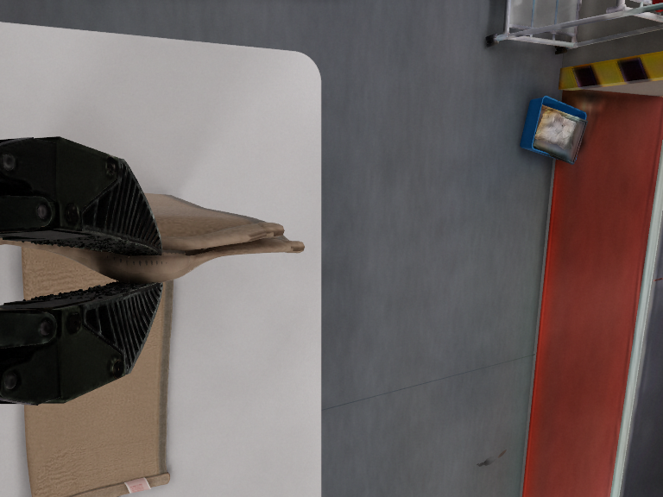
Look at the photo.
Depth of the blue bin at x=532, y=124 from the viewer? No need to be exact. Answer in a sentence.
The camera is separated from the blue bin at x=532, y=124 by 1.9 meters.
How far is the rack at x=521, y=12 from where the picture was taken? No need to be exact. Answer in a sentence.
The camera is separated from the rack at x=521, y=12 by 1.7 meters.
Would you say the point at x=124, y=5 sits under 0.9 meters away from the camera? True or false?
false
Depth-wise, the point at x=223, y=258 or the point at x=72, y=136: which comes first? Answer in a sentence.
When the point at x=223, y=258 and the point at x=72, y=136 are compared by distance to the camera, the closer is the point at x=72, y=136.
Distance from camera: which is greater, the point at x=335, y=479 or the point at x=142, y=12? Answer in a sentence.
Of the pair the point at x=335, y=479 and the point at x=142, y=12, the one farther out is the point at x=335, y=479.
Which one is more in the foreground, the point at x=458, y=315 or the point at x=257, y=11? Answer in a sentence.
Of the point at x=458, y=315 and the point at x=257, y=11, the shallower in depth is the point at x=257, y=11.
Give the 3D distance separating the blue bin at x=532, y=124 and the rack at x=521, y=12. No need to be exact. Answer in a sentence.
The straight-line distance between the blue bin at x=532, y=124 and the rack at x=521, y=12 is 0.4 meters.
